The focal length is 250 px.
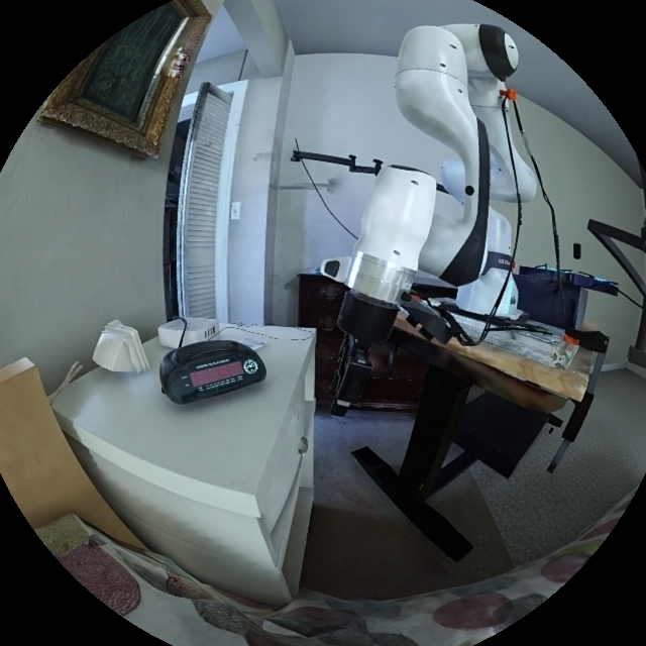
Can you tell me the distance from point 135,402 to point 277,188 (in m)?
1.512

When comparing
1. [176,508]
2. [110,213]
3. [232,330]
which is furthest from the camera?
[232,330]

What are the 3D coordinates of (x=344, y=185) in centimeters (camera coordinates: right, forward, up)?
(13.8, 139.3, 87.9)

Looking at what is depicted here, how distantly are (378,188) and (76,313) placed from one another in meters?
0.523

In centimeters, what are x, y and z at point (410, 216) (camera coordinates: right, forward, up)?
(9.8, 24.6, 12.0)

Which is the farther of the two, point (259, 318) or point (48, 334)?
point (259, 318)

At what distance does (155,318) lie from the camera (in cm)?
51.7

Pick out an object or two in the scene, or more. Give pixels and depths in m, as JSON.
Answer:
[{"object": "beige angular block", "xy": [124, 353], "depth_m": 0.280}, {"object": "black radio alarm clock", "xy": [179, 380], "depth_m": 0.241}]

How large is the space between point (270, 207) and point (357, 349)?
50.94 inches

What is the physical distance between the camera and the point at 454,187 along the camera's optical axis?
1.509 feet

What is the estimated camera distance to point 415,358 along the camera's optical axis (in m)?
1.171

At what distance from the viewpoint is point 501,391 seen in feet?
1.192

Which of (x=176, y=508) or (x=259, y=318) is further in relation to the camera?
(x=259, y=318)

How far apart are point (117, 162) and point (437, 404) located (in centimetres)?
89.4

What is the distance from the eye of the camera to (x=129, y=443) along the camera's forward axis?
0.168 metres

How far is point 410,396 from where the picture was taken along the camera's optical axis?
123.6cm

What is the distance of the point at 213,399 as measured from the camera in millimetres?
271

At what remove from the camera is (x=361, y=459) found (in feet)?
2.793
